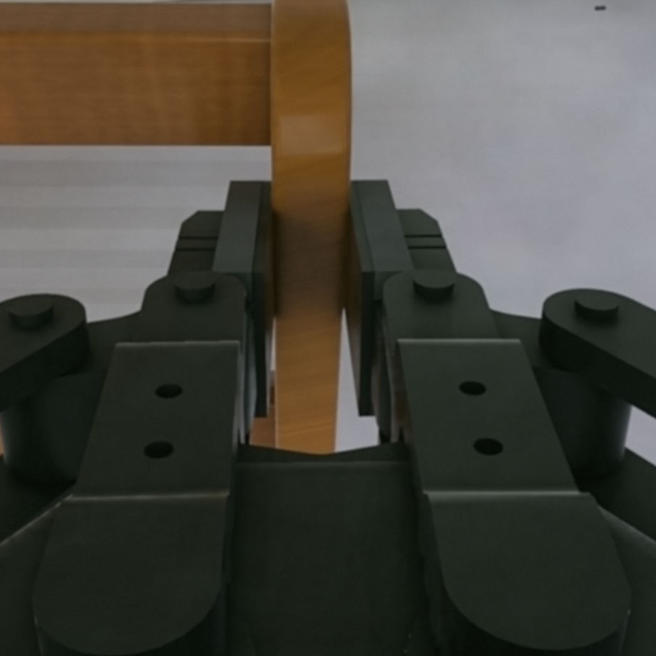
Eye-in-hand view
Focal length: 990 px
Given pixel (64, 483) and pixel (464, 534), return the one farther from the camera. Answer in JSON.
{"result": "pixel (64, 483)"}

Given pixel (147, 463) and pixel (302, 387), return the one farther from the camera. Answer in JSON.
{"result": "pixel (302, 387)"}

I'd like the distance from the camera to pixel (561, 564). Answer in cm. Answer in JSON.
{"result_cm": 6.6}

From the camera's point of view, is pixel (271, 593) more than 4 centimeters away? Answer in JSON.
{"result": true}

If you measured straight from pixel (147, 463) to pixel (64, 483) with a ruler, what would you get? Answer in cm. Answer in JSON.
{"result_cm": 4.1}

